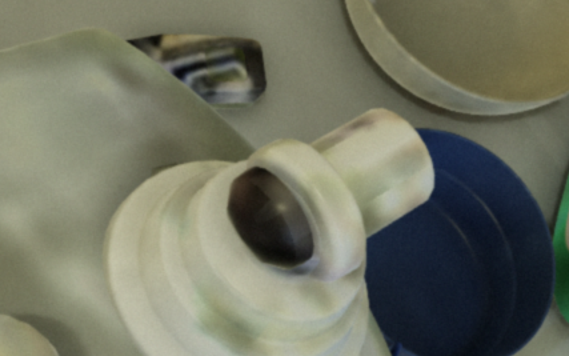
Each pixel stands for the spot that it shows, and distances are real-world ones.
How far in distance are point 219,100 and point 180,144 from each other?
22.2 centimetres

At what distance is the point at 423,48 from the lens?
531 mm

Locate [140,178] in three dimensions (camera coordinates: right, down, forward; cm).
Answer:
(-3.3, 0.0, 23.4)

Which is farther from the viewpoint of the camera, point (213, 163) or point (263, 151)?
point (213, 163)

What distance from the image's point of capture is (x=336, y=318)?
0.668 ft

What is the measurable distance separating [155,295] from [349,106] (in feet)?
1.017

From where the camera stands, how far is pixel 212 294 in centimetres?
20.0

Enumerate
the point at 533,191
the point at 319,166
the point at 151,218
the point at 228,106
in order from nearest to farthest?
the point at 319,166, the point at 151,218, the point at 228,106, the point at 533,191

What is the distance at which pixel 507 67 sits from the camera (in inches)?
21.21

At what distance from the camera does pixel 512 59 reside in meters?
0.542

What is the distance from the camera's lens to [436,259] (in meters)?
0.487

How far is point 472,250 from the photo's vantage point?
49.4cm

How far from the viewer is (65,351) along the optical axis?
0.668 feet

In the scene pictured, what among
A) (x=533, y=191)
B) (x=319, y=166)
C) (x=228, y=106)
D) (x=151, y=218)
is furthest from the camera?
(x=533, y=191)

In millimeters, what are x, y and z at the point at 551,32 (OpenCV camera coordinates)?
(140, -76, 541)

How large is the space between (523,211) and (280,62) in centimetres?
13.7

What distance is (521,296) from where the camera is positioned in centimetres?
46.4

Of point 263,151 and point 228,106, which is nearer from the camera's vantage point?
point 263,151

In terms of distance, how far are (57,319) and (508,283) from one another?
0.307 m

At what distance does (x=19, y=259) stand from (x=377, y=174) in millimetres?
76

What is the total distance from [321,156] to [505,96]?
355mm

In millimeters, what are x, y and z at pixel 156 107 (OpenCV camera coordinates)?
(-31, -17, 254)

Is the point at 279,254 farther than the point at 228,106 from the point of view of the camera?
No
